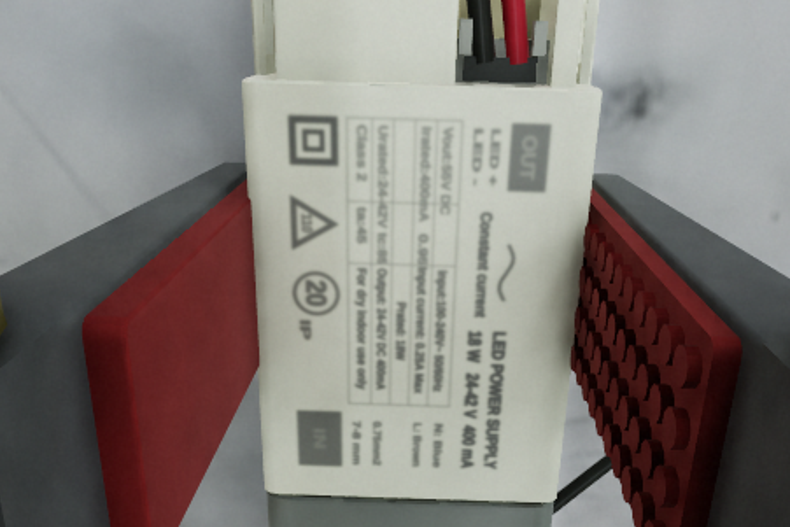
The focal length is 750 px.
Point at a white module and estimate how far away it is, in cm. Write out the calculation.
Location: (433, 387)
Endpoints: (248, 193), (589, 204)
Size in pixels = sqrt((589 - 248)^2 + (204 - 193)^2) = 341 px
Real size ≈ 3.9 cm
Distance from the camera = focal length * real size / size in pixels = 750 * 3.9 / 341 = 8.6 cm
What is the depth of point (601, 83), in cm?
12.2
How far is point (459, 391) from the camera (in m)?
0.095
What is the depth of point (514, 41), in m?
0.083
